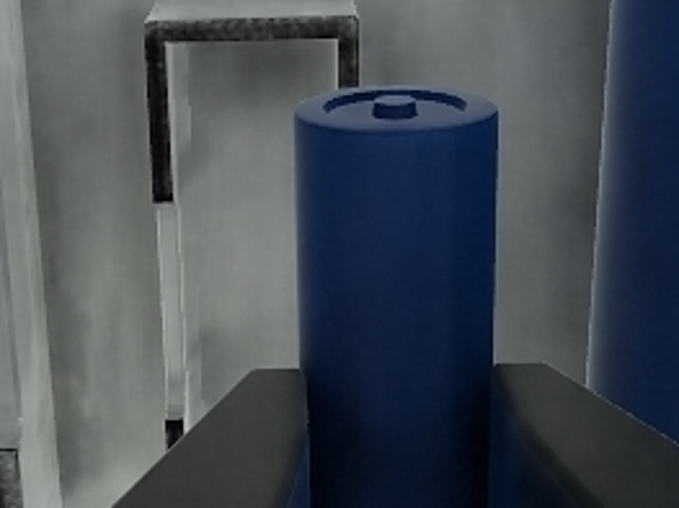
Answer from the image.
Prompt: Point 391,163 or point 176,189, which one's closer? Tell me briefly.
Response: Point 391,163 is nearer the lens.

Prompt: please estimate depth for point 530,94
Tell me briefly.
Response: Roughly 0.146 meters.

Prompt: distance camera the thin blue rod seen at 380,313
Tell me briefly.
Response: Maybe 0.100 meters.

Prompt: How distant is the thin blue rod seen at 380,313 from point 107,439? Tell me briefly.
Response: Around 0.065 meters, point to point.

